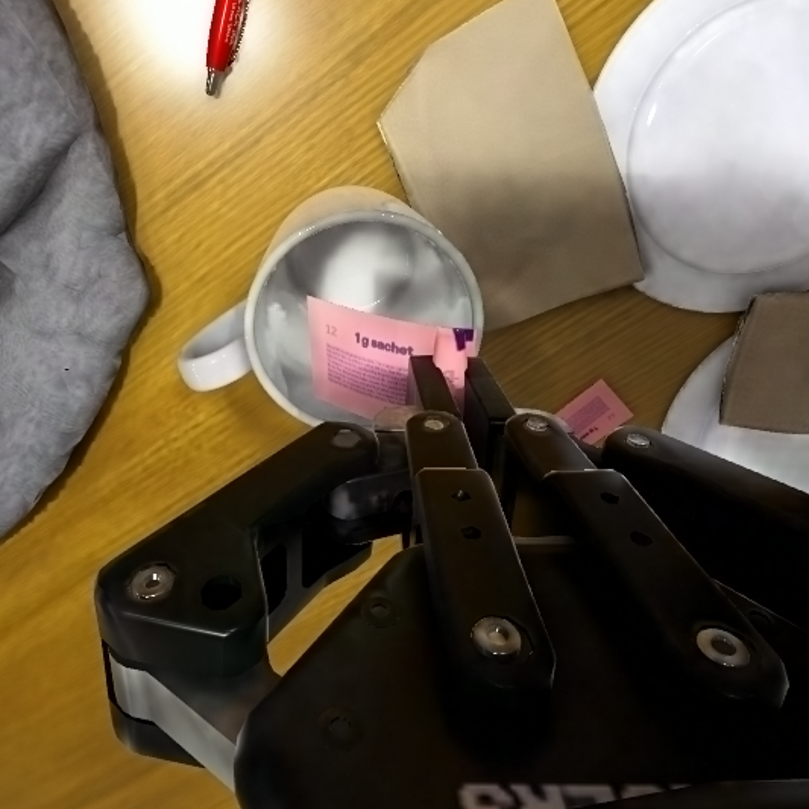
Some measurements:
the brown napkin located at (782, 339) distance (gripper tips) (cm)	29.2
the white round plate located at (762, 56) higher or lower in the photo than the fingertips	higher
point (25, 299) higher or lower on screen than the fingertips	higher
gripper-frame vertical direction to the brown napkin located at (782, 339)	down
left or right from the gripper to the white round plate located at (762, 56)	right
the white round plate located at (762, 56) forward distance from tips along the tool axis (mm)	171
